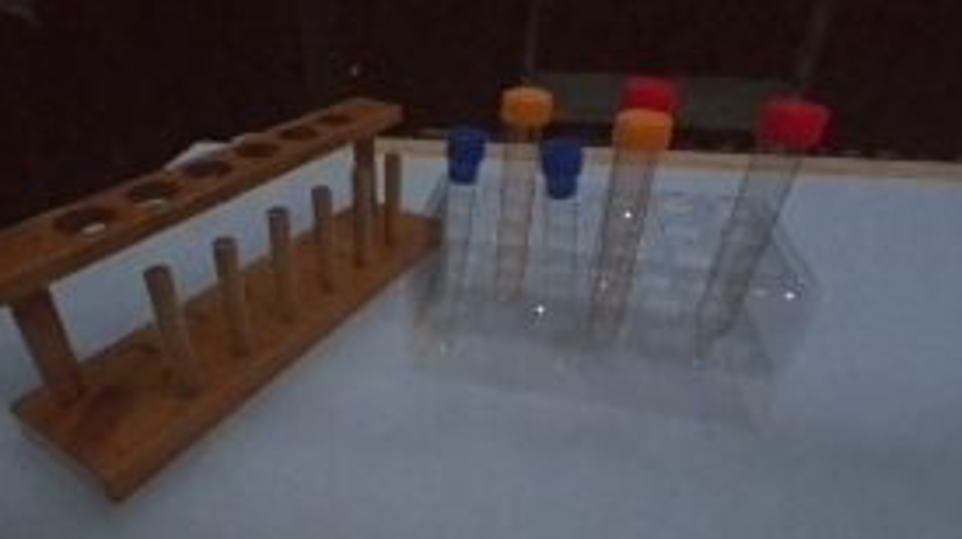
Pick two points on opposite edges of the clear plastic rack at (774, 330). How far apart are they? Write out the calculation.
True size ≈ 15.5 cm
Edges: (406, 257), (810, 325)
Size in the image = √((810 − 406)² + (325 − 257)²) = 410 px
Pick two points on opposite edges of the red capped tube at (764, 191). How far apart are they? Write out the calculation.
True size ≈ 4.1 cm
Edges: (745, 244), (782, 143)
Size in the image = √((782 − 745)² + (244 − 143)²) = 108 px
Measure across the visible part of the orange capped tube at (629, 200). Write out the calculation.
True size ≈ 3.3 cm
Edges: (625, 230), (638, 150)
Size in the image = √((638 − 625)² + (230 − 150)²) = 81 px
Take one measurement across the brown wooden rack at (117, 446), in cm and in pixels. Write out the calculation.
True size ≈ 10.8 cm
Edges: (162, 168), (248, 398)
Size in the image = √((248 − 162)² + (398 − 168)²) = 246 px
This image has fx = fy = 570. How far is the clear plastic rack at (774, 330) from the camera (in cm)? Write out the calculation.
Distance from the camera = focal length × true size ÷ size in the image = 570 × 15.5 ÷ 410 = 21.5 cm
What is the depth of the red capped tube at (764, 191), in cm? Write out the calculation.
Distance from the camera = focal length × true size ÷ size in the image = 570 × 4.1 ÷ 108 = 21.6 cm
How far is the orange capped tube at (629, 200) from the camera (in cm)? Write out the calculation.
Distance from the camera = focal length × true size ÷ size in the image = 570 × 3.3 ÷ 81 = 23.2 cm
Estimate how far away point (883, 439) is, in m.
0.23
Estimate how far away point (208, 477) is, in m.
0.22
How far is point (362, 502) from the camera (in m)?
0.21
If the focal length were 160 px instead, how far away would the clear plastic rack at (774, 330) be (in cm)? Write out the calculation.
Distance from the camera = focal length × true size ÷ size in the image = 160 × 15.5 ÷ 410 = 6.0 cm
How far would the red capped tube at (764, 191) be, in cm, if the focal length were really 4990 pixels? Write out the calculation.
Distance from the camera = focal length × true size ÷ size in the image = 4990 × 4.1 ÷ 108 = 189.4 cm
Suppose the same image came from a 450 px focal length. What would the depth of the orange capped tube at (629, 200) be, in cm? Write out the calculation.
Distance from the camera = focal length × true size ÷ size in the image = 450 × 3.3 ÷ 81 = 18.3 cm
